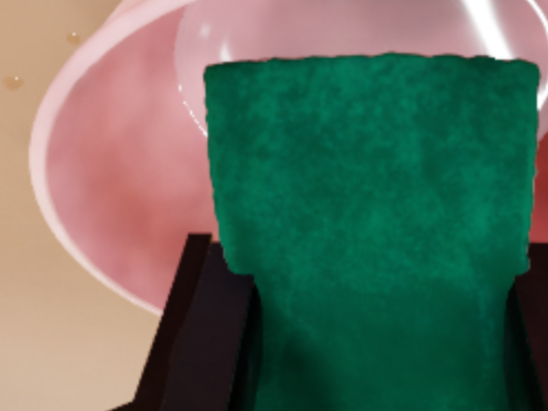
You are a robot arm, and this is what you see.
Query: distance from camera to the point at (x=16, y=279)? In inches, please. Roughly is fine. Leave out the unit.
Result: 12
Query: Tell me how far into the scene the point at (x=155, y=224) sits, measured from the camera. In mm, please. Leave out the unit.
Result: 178
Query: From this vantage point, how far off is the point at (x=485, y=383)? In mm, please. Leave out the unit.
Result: 130
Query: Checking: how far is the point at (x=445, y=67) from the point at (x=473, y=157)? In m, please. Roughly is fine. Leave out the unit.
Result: 0.02
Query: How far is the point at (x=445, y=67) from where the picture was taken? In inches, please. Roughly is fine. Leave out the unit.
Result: 5
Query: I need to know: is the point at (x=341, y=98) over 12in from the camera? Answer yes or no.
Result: No
